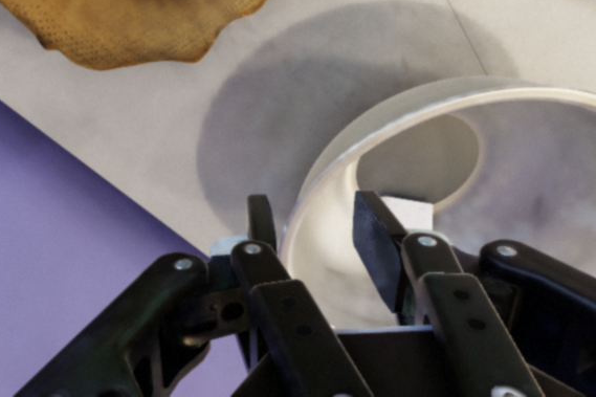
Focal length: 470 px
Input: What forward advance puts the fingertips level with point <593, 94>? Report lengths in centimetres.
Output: 3.2 centimetres
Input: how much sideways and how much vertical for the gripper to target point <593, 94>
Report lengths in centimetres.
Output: 12.2 centimetres to the right; 3.6 centimetres up
